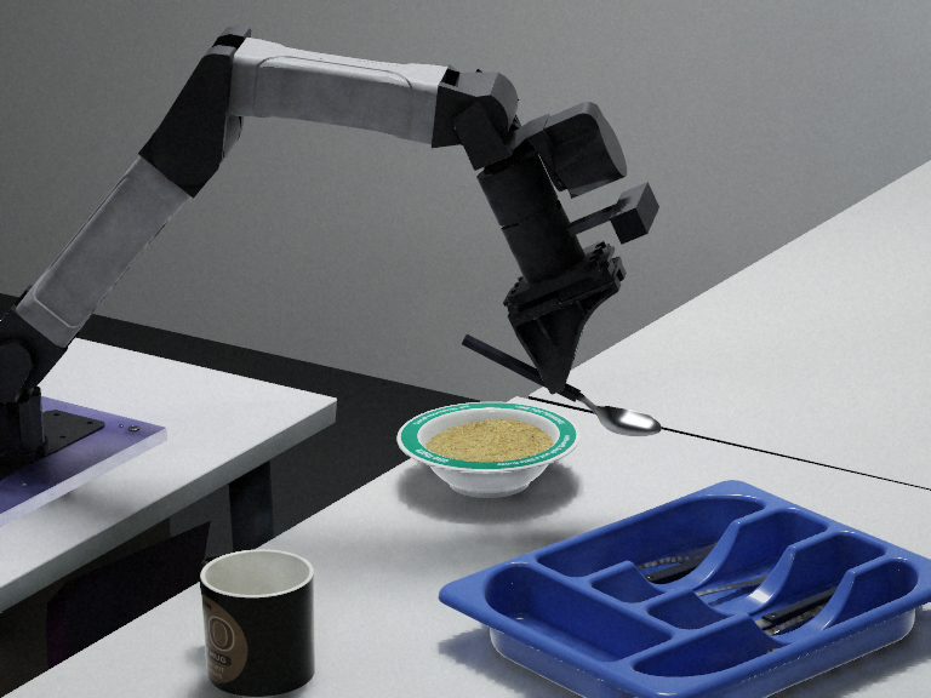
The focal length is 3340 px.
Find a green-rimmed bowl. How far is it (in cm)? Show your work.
Position in the image: (569, 435)
Opposite edges: (401, 450), (573, 450)
Size in the image = 573 - 401 = 172 px
Physical size ≈ 15.5 cm
Depth = focal length × physical size / size in the image = 3340 × 15.5 / 172 = 301.0 cm
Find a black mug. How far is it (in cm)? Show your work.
Position in the image: (262, 635)
Opposite edges: (203, 624), (313, 621)
Size in the image = √((313 - 203)² + (624 - 621)²) = 110 px
Physical size ≈ 8.8 cm
Depth = focal length × physical size / size in the image = 3340 × 8.8 / 110 = 267.2 cm
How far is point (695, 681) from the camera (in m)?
2.57
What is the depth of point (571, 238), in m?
2.89
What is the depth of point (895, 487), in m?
3.04
